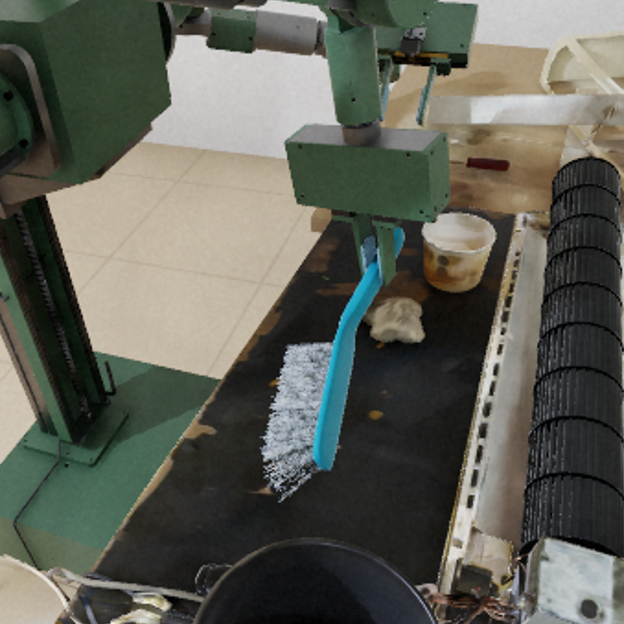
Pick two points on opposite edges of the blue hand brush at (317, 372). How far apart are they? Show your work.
Actual span: about 6.7 cm
Opposite edges: (285, 364), (349, 381)
Span in pixels = sqrt((349 - 285)^2 + (381 - 364)^2) = 66 px
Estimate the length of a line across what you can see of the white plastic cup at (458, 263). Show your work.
Actual span: about 13.1 cm
Opposite edges: (458, 213), (458, 292)
Span in pixels = 292 - 213 = 79 px
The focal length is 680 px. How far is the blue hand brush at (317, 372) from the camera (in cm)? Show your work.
Distance from the camera = focal length * actual span / span in pixels = 680 * 6.7 / 66 = 69.0 cm
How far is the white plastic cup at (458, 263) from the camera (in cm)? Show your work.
Distance from the camera = focal length * actual span / span in pixels = 680 * 13.1 / 79 = 112.8 cm
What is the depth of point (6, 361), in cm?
213.1
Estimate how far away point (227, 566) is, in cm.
71.5
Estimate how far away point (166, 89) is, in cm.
105.1
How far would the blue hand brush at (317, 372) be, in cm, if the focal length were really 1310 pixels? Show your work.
Distance from the camera = focal length * actual span / span in pixels = 1310 * 6.7 / 66 = 133.0 cm
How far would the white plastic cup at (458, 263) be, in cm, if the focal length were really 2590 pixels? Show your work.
Distance from the camera = focal length * actual span / span in pixels = 2590 * 13.1 / 79 = 429.5 cm
